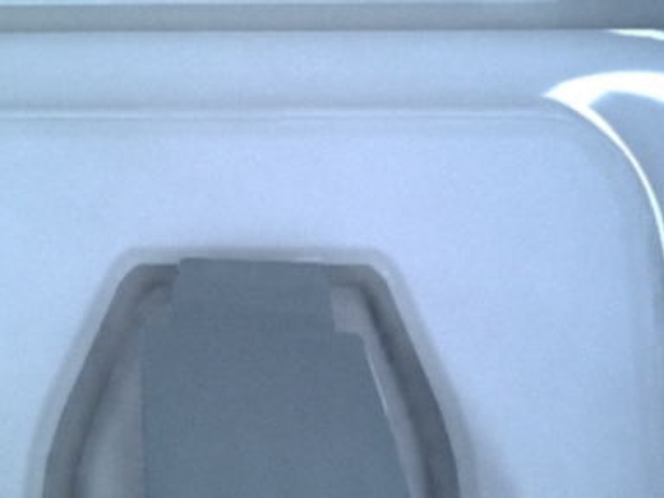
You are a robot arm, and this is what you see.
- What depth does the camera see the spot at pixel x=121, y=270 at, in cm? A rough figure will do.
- 12 centimetres.
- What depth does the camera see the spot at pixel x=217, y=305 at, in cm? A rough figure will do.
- 11 centimetres.
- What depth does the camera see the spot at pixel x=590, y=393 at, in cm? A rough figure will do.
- 12 centimetres.
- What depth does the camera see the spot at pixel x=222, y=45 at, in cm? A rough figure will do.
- 13 centimetres.
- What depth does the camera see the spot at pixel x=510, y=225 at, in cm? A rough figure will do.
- 12 centimetres.
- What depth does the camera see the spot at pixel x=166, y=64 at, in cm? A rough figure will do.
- 13 centimetres.
